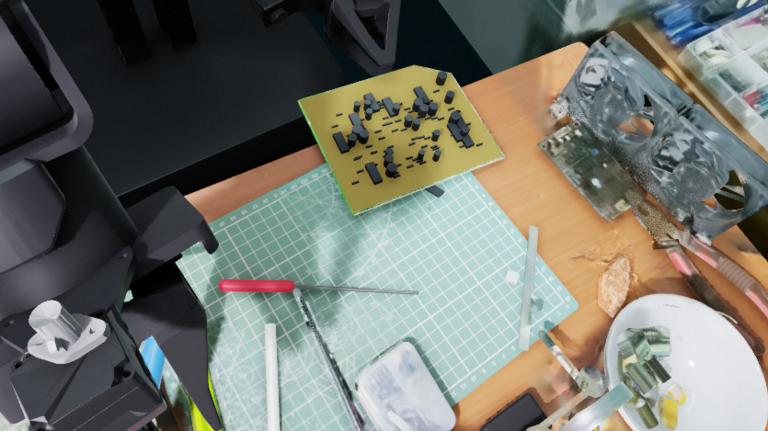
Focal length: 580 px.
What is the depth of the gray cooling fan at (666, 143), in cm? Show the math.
True span: about 18.4 cm
Endpoints: (577, 67), (750, 215)
Span in the image = sqrt((750 - 577)^2 + (215 - 67)^2) = 228 px
Distance = focal length * true span / span in the image = 580 * 18.4 / 228 = 46.8 cm
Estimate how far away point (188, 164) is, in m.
1.053
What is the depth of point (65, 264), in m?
0.202
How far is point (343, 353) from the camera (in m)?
0.429
